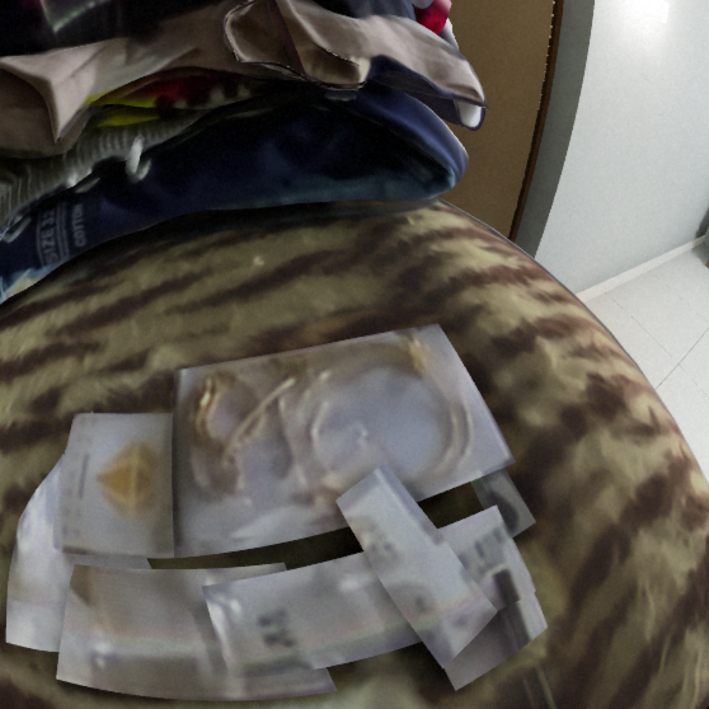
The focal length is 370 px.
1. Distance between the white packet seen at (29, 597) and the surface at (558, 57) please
44.1 inches
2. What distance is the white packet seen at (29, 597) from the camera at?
2.1 inches
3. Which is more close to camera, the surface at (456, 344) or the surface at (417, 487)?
the surface at (417, 487)
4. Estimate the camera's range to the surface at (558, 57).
24.0 inches
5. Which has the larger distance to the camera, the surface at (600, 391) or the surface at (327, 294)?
the surface at (327, 294)
